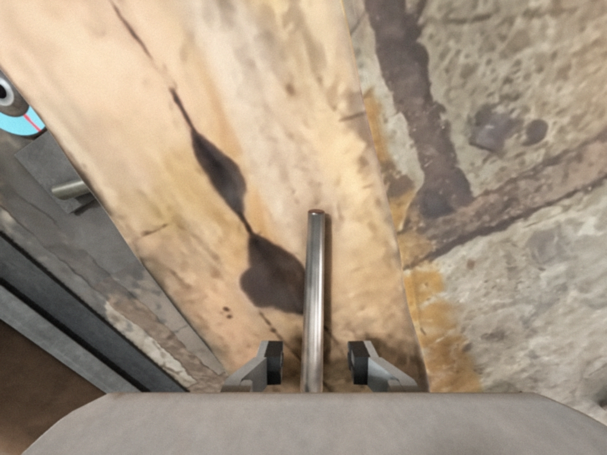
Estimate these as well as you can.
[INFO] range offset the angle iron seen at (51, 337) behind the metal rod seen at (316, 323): 7 inches.
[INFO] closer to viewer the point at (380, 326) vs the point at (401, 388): The point at (401, 388).
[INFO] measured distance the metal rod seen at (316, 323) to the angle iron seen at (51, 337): 18 inches.
